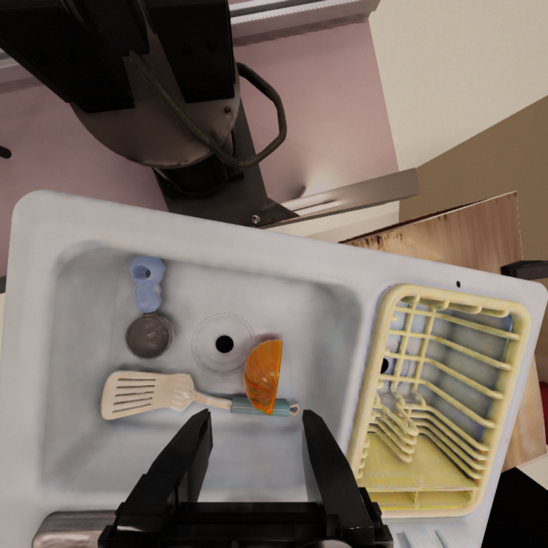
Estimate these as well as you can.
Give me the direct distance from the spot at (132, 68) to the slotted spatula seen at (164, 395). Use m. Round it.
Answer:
0.25
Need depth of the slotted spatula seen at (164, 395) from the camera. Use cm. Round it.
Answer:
18
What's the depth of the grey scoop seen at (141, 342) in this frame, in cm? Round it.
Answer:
17
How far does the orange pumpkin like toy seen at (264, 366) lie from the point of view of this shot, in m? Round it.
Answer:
0.15
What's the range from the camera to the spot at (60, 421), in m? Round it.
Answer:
0.13
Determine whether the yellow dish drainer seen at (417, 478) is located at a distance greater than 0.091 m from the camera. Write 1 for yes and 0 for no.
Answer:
1
